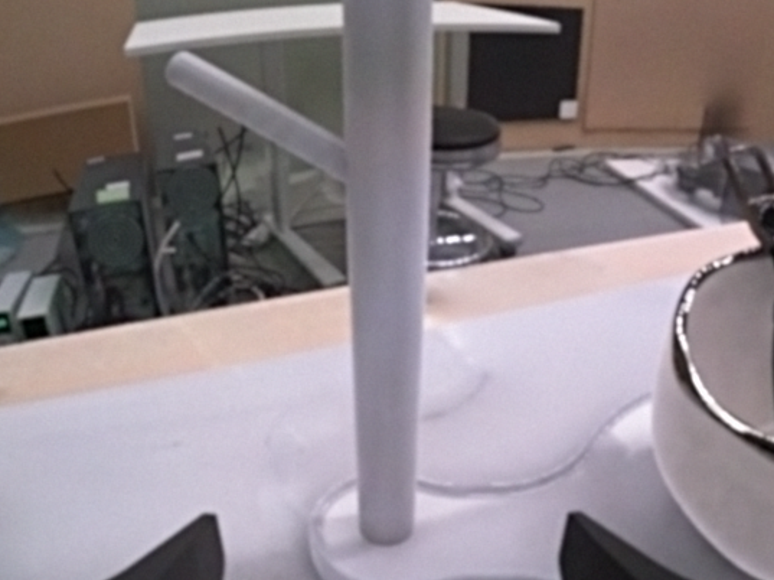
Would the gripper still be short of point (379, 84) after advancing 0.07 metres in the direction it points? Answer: Nope.
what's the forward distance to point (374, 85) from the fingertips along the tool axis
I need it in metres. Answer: 0.038 metres.
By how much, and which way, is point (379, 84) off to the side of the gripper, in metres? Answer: Left by 0.003 metres.
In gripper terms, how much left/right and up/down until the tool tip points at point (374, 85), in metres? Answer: Left by 0.004 metres / up by 0.084 metres.
